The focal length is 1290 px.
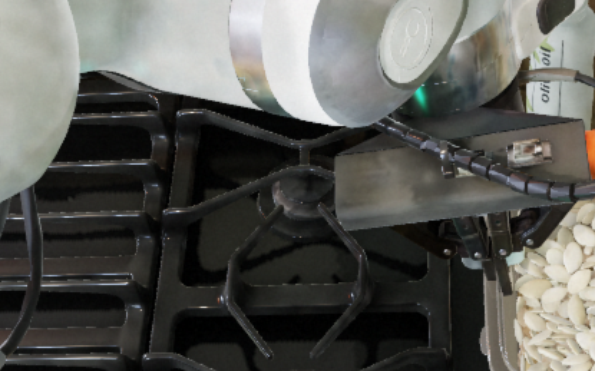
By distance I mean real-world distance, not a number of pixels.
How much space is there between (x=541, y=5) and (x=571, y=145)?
94 millimetres

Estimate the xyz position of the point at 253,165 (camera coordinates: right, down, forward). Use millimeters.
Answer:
(-38, -17, 1096)

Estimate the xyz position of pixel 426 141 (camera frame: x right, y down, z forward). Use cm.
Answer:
(6.6, -2.3, 65.9)

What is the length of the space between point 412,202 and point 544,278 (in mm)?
229

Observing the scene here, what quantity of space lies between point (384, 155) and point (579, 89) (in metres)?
0.344

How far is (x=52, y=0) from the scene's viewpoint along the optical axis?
420 millimetres

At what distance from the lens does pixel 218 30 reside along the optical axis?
592 mm

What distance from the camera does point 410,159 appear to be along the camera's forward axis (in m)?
0.671

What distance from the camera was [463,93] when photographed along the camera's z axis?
68.2 centimetres

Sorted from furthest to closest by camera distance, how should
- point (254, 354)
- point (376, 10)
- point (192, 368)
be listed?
point (254, 354) > point (192, 368) > point (376, 10)

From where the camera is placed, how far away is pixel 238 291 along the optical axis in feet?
3.189

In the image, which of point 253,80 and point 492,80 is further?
point 492,80

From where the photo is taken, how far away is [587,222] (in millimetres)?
861

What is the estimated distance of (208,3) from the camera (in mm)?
594

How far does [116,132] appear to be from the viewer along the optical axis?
1138 millimetres

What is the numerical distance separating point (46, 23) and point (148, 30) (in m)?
0.206

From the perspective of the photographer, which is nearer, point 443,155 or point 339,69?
point 339,69

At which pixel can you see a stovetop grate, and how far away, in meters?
[274, 301], 0.979 meters
